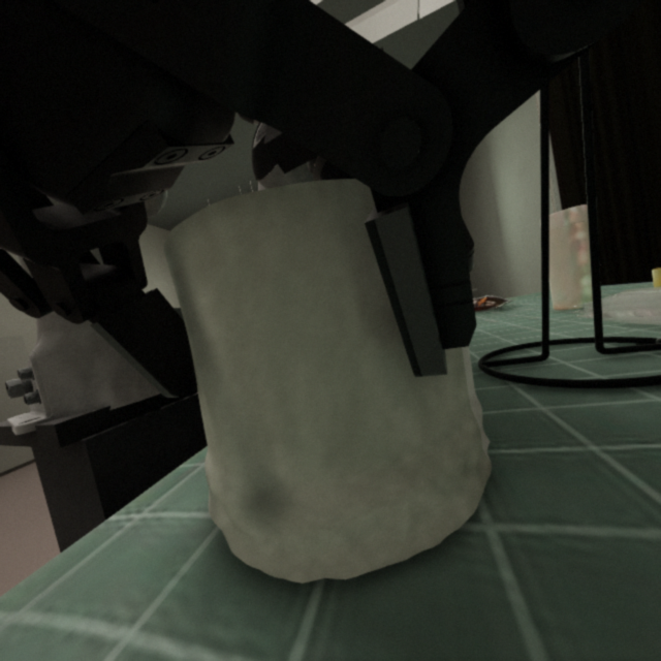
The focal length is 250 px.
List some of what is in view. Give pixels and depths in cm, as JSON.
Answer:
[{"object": "black toilet paper holder", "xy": [638, 381], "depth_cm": 13.5}]

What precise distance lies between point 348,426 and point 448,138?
0.063m

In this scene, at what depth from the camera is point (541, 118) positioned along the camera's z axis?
171 mm

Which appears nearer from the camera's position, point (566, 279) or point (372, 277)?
point (372, 277)

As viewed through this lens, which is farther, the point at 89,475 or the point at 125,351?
the point at 89,475

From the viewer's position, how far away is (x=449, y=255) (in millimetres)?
43

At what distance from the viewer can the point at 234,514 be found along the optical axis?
0.263ft

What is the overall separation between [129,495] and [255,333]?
0.363 m

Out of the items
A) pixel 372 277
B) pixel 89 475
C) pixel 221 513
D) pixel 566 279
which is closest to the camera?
pixel 372 277

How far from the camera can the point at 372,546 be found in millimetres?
69

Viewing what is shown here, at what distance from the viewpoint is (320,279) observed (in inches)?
2.55

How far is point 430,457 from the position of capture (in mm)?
76

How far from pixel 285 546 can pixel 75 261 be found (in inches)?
3.83

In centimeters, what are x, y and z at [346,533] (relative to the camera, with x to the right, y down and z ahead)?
(0.4, 5.5, 6.8)

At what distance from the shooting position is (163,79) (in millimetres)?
37

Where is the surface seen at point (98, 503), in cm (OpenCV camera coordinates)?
(-24.8, 18.5, 27.1)

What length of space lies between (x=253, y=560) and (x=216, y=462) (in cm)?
3.4

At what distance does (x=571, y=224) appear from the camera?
41.4 centimetres
